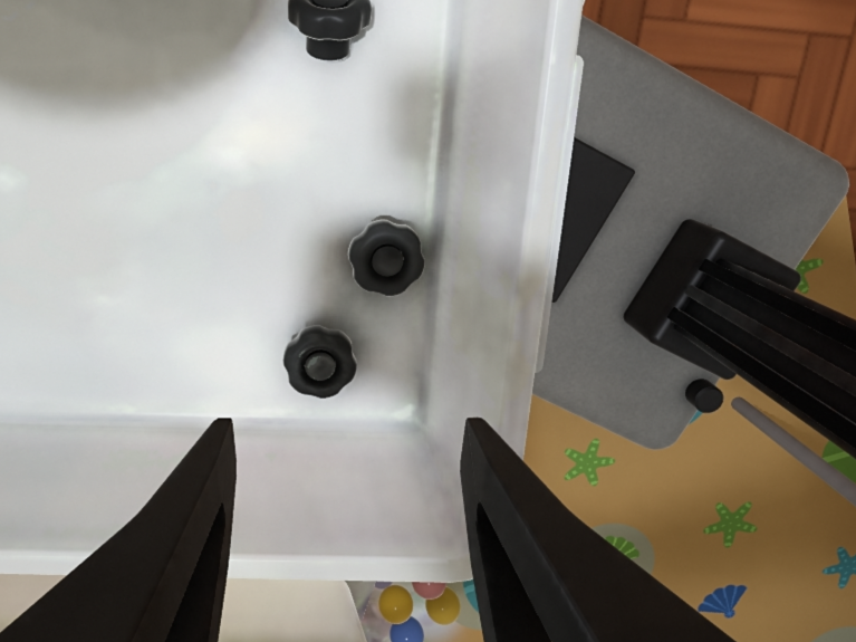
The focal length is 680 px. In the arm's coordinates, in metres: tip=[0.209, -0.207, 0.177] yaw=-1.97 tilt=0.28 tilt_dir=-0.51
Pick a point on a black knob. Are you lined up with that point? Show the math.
Black knob: at (326, 371)
Going straight down, the gripper lands at: (324, 214)
Gap right in the picture ≈ 0.000 m
Gap up in the picture ≈ -0.070 m
Picture right, in the arm's axes = (cos(yaw), sin(yaw)) = (cos(-1.97), sin(-1.97)) = (-0.389, -0.921)
Picture up, in the arm's axes = (-sin(yaw), cos(yaw)) = (0.921, -0.389)
Move = gap right × picture right + gap up × picture up = 0.000 × (-0.389, -0.921) + (-0.070) × (0.921, -0.389) = (-0.064, 0.027) m
Target = tip + move = (0.209, -0.207) + (-0.064, 0.027) = (0.145, -0.180) m
Length of the move = √((-0.064)² + 0.027²) = 0.069 m
Lined up (within 0.02 m)? 0.069 ≥ 0.02, so no
